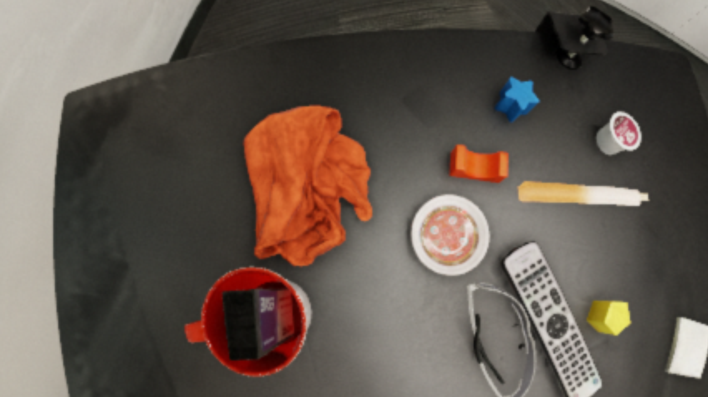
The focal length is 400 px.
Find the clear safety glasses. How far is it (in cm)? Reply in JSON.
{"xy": [517, 396], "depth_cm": 40.4}
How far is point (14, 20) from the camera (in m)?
0.500
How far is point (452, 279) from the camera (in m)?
0.428
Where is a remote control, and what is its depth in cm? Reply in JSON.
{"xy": [534, 296], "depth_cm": 40.8}
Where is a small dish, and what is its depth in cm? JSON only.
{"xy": [461, 228], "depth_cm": 42.9}
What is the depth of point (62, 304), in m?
0.406
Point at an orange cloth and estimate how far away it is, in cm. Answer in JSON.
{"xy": [329, 165], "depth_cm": 42.4}
